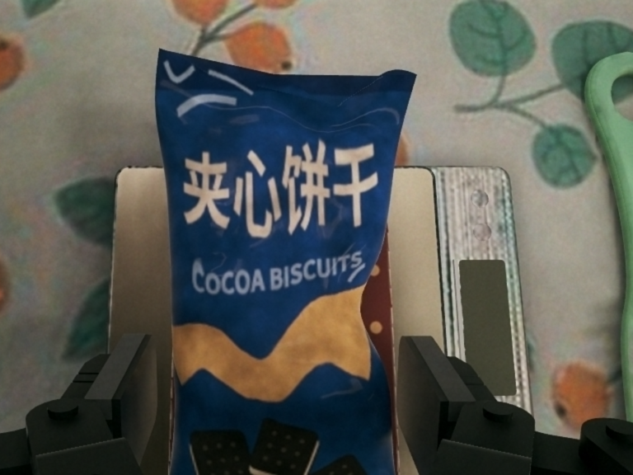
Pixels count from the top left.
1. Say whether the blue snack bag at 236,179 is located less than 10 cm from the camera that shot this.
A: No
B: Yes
A
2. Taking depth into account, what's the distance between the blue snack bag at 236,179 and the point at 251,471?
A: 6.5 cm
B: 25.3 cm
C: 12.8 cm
A
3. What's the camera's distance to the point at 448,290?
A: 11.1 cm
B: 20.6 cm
B
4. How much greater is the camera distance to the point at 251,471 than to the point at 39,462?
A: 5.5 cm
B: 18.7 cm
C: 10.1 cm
A
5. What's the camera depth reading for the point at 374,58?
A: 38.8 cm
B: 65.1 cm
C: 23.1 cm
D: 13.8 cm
C
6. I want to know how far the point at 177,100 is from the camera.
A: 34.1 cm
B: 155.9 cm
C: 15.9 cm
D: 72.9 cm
C
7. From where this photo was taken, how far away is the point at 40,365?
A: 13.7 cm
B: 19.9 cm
B
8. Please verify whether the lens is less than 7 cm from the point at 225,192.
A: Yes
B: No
B
